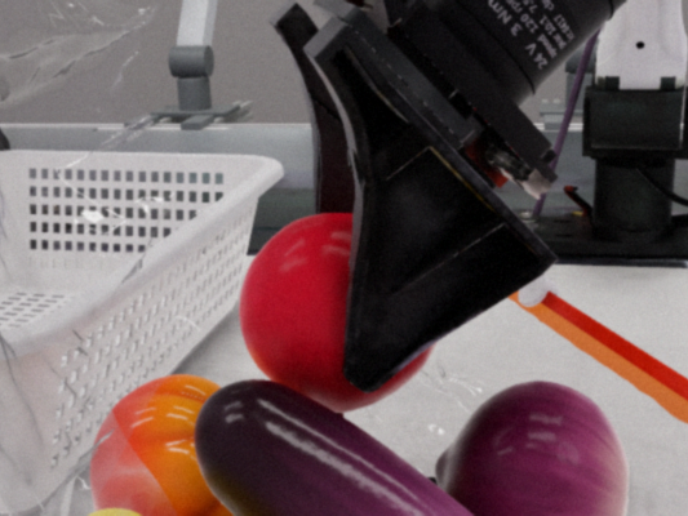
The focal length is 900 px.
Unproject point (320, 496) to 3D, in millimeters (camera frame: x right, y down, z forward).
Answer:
(-7, 70, 265)

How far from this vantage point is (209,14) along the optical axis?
1.476 meters

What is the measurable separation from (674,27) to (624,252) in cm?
18.5

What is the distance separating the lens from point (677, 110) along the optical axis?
66.2 centimetres

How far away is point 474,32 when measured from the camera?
28.8cm

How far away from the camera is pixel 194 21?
4.790 ft

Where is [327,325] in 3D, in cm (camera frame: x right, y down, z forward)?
(-0.6, 2.3, 30.3)

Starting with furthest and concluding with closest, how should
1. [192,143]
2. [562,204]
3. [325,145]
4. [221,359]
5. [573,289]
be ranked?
[192,143] > [562,204] > [573,289] > [221,359] > [325,145]

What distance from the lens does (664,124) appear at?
0.673 metres

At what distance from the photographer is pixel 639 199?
717 mm

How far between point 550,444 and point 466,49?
5.12 inches

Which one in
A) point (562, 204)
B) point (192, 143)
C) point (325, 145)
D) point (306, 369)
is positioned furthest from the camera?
point (192, 143)

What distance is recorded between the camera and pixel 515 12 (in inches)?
11.28

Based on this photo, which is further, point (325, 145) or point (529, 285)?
point (529, 285)

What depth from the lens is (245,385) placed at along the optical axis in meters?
0.294

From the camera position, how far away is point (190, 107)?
1459 mm

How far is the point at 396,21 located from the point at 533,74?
0.059 m

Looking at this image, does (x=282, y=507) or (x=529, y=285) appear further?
(x=529, y=285)

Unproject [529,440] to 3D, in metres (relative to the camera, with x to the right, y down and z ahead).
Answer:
(0.061, 0.060, 0.296)

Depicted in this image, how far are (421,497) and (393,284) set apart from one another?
0.228 ft

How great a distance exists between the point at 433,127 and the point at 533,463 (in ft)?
0.378

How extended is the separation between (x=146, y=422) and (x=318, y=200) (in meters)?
0.111

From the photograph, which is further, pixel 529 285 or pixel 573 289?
pixel 573 289
